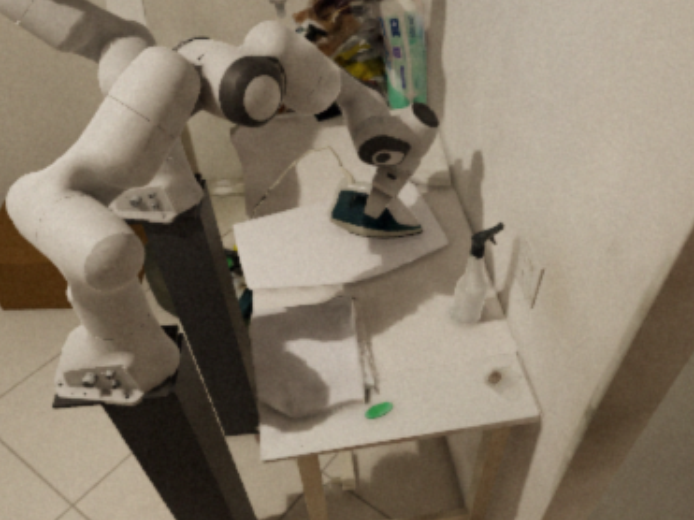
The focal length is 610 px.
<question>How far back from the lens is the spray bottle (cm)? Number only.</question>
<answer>127</answer>
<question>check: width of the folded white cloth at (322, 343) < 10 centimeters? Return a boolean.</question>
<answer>False</answer>
